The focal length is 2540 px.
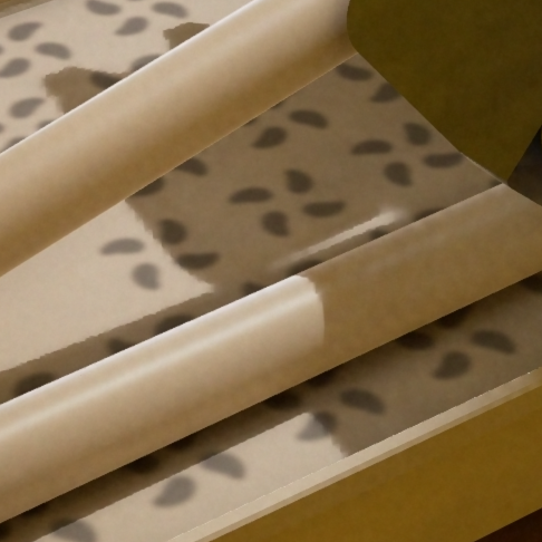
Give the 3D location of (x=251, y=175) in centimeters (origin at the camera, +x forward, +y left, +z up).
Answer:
(47.6, 0.4, 1.8)

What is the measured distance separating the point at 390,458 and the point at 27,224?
0.075m

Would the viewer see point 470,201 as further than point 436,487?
Yes

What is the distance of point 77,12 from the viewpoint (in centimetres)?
52.3

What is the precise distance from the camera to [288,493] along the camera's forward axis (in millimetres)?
358

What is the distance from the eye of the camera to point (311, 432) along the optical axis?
41.7 cm

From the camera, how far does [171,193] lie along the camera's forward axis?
0.471 m

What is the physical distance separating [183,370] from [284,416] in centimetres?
2.3

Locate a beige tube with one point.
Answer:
(55, 416)

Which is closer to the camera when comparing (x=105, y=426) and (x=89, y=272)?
(x=105, y=426)

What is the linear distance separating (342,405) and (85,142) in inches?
2.44

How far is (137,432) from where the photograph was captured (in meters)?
0.402

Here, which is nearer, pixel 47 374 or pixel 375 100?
pixel 47 374

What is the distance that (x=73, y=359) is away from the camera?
0.432 meters

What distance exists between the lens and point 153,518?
1.314 feet

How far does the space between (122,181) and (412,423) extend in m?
0.062

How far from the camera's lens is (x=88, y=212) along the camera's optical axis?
16.11 inches

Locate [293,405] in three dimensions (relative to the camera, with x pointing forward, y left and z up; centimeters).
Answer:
(42.2, -0.4, -2.2)
